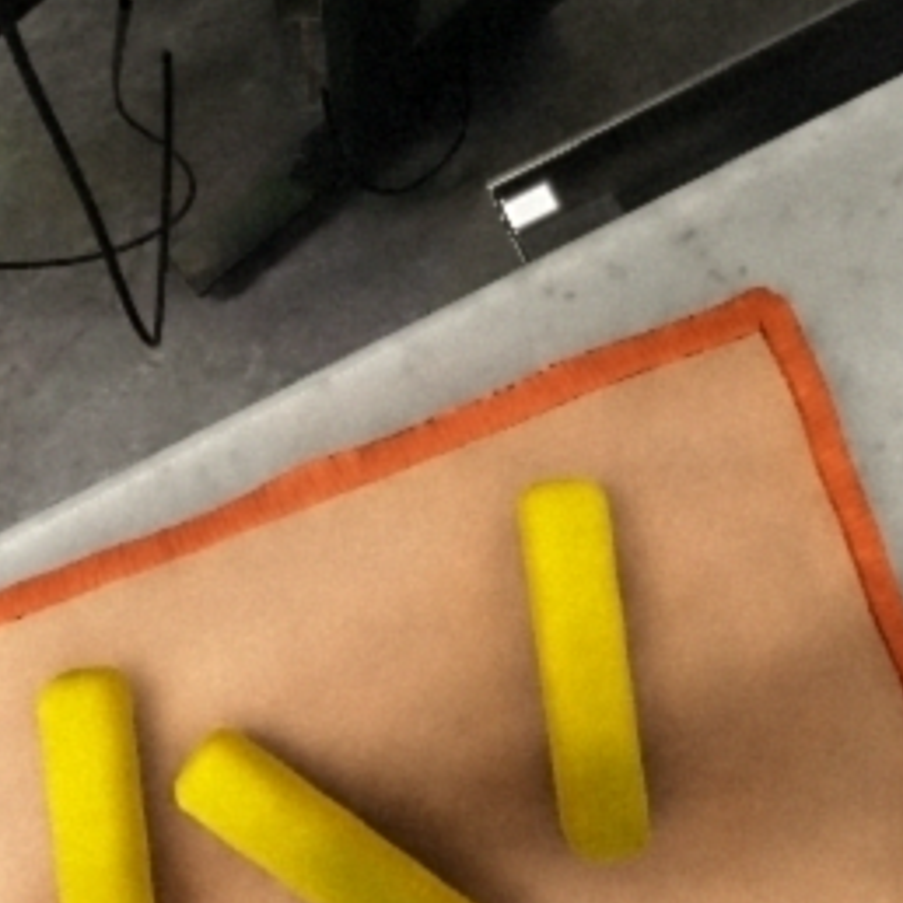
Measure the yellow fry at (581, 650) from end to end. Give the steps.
Actual size ≈ 5.2 cm
Opposite edges: (559, 480), (610, 860)
Apparent size = sqrt((610 - 559)^2 + (860 - 480)^2) = 383 px
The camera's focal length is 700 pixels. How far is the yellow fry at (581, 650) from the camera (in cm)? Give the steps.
Distance = focal length * actual size / apparent size = 700 * 5.2 / 383 = 9.5 cm
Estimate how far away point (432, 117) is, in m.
0.96
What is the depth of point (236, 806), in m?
0.10
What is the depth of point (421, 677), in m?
0.10
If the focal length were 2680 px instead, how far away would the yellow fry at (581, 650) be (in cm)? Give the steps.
Distance = focal length * actual size / apparent size = 2680 * 5.2 / 383 = 36.4 cm
